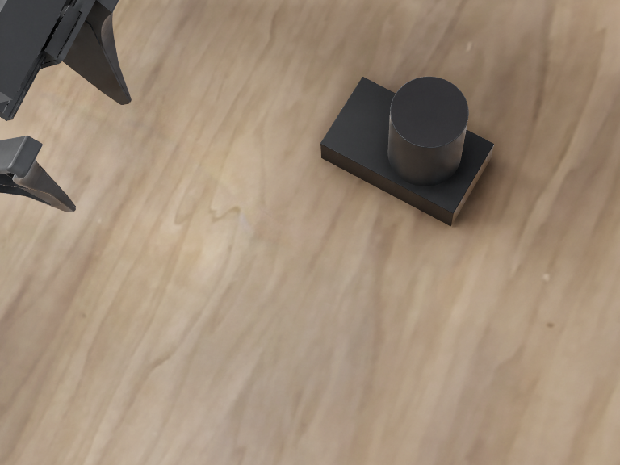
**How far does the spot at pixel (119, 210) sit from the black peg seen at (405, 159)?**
about 23.2 centimetres

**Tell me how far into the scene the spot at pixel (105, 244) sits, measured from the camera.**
about 104.7 centimetres

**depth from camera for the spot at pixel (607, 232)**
about 103.7 centimetres

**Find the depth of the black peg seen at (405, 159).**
about 98.7 centimetres

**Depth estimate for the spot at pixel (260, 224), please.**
about 104.8 centimetres

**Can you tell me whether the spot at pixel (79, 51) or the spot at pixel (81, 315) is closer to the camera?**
the spot at pixel (79, 51)

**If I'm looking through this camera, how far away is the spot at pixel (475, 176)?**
about 102.5 centimetres

